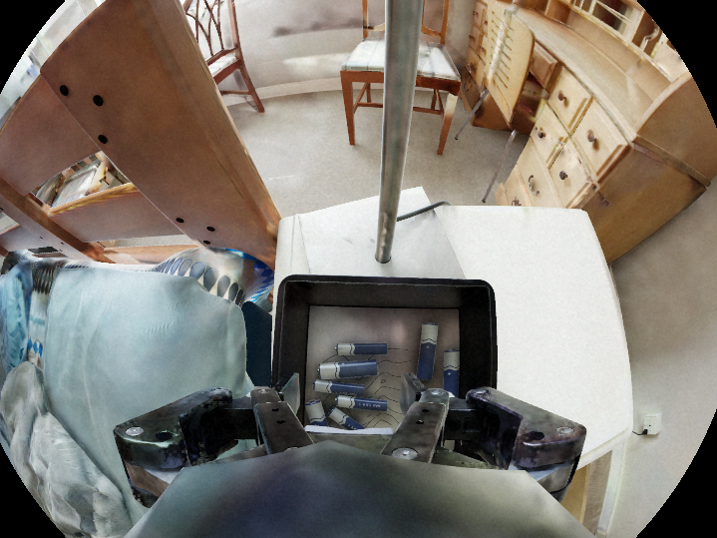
Seen from the camera, which is farther off, the small battery at (363,402) or the table lamp at (430,253)? the table lamp
Camera distance of the large battery at (323,368)? A rough figure will do. 21 centimetres
Find out if the chair at (446,78) is farther than 40 centimetres from the camera
Write 1 for yes and 0 for no. 1
For the log: distance between the small battery at (363,402) and the large battery at (323,368)? A rough figure will do. 4 centimetres
Any idea how far the table lamp at (430,253) is from the point at (387,467)? A rough figure will do. 26 centimetres
Let me check the distance from the point at (148,283) to the chair at (446,78). A rough figure will do. 113 centimetres
